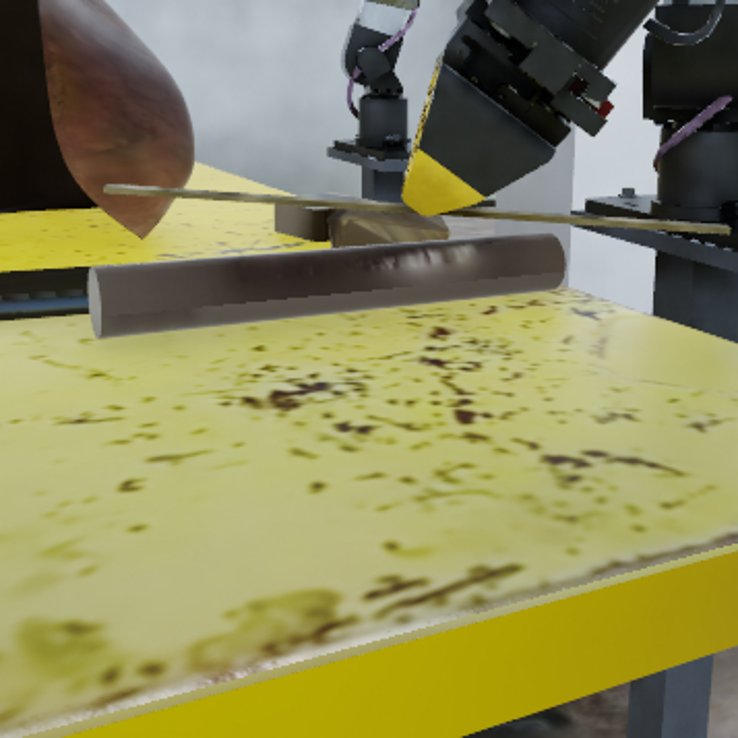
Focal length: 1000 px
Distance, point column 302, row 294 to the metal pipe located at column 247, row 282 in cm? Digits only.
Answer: 2.6
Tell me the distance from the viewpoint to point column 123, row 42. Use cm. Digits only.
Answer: 64.7
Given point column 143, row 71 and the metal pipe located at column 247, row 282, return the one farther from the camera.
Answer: point column 143, row 71
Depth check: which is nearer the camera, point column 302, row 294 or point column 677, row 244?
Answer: point column 302, row 294
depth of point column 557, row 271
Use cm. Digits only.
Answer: 48.8
